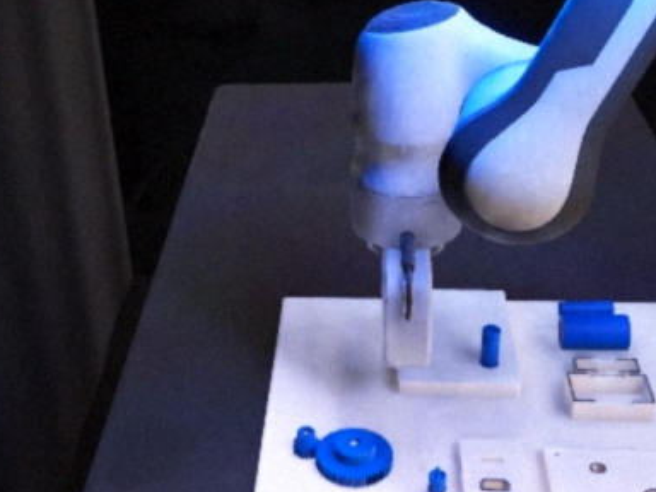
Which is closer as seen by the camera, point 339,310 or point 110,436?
point 110,436

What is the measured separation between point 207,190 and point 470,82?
580mm

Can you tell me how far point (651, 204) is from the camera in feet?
4.08

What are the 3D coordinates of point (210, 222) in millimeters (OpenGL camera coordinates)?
(-136, 27, -1223)

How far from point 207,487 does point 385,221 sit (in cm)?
25.6

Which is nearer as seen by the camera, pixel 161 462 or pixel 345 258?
pixel 161 462

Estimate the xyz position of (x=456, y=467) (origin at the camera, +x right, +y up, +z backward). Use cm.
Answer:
(10.2, -17.6, -85.6)

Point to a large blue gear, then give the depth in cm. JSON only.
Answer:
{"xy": [349, 460], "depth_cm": 83.9}

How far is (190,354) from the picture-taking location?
100.0 centimetres

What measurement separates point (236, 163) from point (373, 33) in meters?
0.62

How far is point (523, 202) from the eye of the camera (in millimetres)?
684

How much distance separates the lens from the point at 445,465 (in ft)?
2.81

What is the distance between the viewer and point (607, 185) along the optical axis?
128.7cm

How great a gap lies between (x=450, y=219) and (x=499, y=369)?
18.5cm

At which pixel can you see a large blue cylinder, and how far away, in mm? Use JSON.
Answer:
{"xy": [583, 335], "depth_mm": 971}

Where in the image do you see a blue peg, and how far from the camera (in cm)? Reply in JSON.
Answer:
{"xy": [491, 361], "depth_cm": 94.2}

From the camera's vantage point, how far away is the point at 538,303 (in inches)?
41.67

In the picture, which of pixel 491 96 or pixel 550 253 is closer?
pixel 491 96

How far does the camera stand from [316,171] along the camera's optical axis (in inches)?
52.51

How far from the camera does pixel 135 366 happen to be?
3.229 feet
